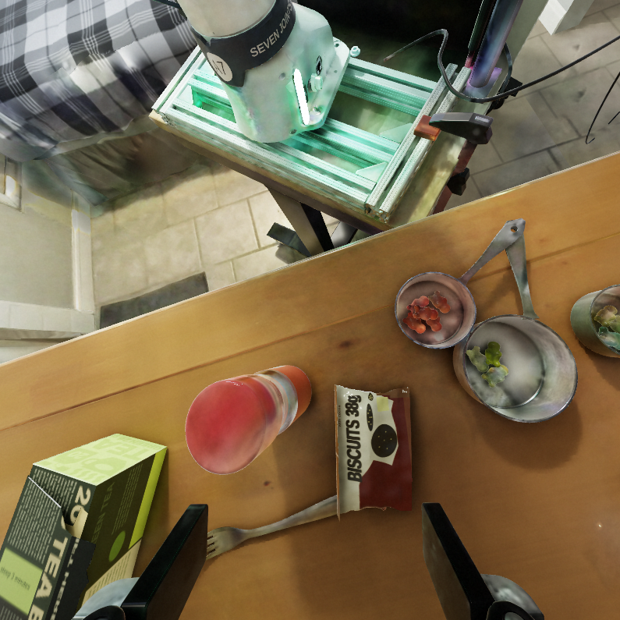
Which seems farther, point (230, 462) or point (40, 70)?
point (40, 70)

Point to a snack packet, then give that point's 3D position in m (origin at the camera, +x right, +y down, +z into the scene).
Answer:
(387, 480), at (0.070, 0.140, 0.239)

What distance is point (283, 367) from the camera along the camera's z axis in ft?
0.882

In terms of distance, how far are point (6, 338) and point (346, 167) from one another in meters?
1.288

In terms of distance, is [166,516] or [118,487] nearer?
[118,487]

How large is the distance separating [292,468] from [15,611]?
0.216m

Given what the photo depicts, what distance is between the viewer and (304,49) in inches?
12.29

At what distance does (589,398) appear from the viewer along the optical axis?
23.0cm

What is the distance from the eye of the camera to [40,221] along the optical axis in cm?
136.2

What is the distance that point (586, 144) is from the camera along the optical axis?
39.23 inches

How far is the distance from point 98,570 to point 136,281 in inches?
57.12

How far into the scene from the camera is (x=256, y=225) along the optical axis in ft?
4.398

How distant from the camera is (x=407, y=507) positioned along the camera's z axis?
237mm

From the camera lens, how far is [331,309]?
0.296 meters

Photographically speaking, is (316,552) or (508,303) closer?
(508,303)

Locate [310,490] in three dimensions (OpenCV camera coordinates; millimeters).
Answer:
(5, 171, 282)

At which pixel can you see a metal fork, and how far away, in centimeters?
[327,508], 27.2 centimeters

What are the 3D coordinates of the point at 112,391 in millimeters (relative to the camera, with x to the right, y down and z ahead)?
(-230, 91, 350)

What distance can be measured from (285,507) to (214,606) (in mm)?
109

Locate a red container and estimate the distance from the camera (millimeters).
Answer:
(294, 383), 244 millimeters
